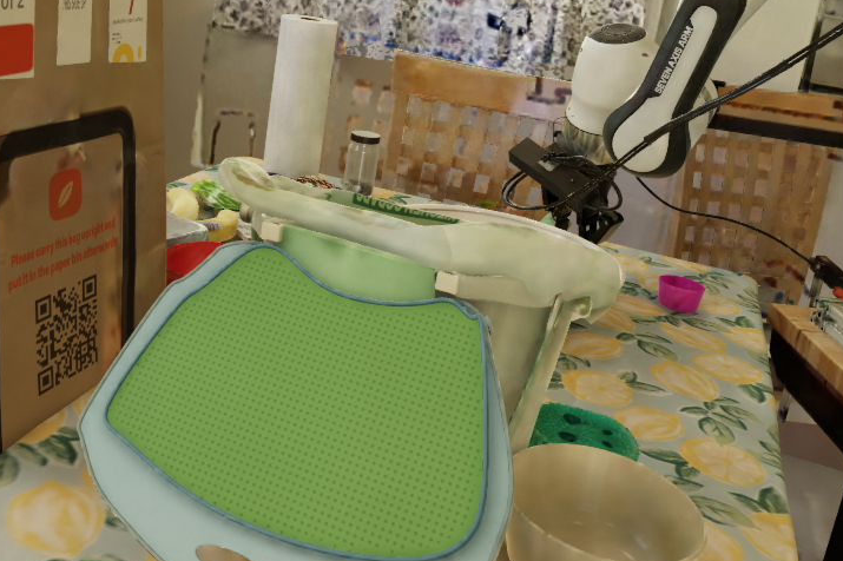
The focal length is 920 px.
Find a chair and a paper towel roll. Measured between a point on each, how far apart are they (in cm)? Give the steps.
Chair: at (809, 230), depth ≈ 221.1 cm
Paper towel roll: at (307, 117), depth ≈ 155.3 cm
Gap in the image plane ≈ 121.3 cm
Depth gap = 221.1 − 155.3 = 65.8 cm
Total distance = √(gap in the image plane² + depth gap²) = √(121.3² + 65.8²) = 138.0 cm
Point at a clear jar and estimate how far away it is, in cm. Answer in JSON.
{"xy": [363, 172], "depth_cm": 154.5}
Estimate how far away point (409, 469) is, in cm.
55.1
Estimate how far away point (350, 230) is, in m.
0.643
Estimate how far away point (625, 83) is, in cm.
115.2
